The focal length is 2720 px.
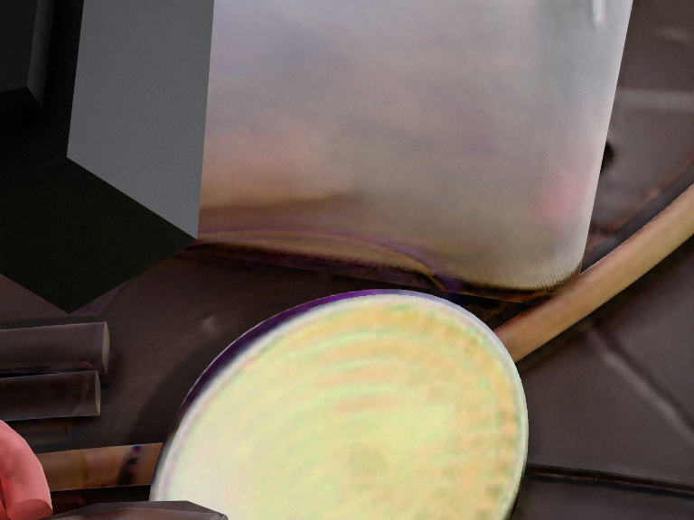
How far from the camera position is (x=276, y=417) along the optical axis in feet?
1.893

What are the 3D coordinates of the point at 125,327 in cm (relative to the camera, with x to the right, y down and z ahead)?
(-5.3, 1.6, 64.7)

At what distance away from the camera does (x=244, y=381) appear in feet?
1.880

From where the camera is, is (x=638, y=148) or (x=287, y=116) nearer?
(x=287, y=116)

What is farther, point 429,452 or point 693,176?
point 693,176

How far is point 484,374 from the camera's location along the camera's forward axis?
0.599 meters

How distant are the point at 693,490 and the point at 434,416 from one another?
0.064 metres

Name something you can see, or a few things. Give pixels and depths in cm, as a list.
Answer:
- brown curved rod [611,279]: 63.9 cm
- dark curved strips [58,392]: 62.4 cm

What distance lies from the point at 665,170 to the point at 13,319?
6.43 inches

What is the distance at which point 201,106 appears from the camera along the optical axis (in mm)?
355

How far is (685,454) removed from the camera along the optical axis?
24.54 inches

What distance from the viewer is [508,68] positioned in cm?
56.1

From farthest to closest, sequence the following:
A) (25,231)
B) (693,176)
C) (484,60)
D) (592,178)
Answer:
1. (693,176)
2. (592,178)
3. (484,60)
4. (25,231)

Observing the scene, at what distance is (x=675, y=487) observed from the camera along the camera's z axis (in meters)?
0.613

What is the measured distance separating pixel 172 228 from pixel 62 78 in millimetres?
23

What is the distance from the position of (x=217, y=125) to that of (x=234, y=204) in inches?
1.29

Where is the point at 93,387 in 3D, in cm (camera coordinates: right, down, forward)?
(-5.8, 2.9, 62.3)

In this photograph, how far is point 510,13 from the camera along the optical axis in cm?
54.4
